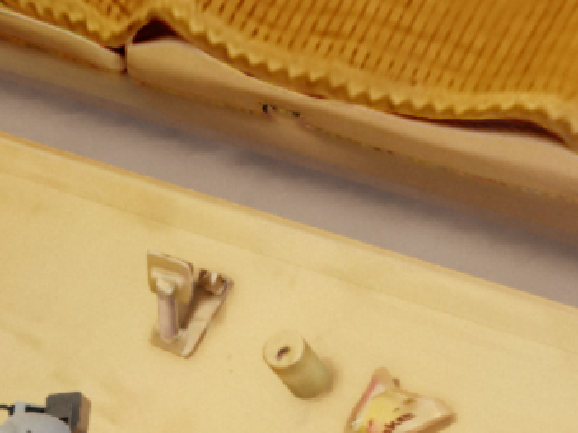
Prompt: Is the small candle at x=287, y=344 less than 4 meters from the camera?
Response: yes

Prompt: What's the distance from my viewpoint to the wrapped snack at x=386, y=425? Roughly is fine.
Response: 2.7 meters

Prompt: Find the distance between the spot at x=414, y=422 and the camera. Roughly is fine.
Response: 2.7 meters

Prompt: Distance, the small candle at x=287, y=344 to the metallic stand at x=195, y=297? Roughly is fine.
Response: 0.2 meters

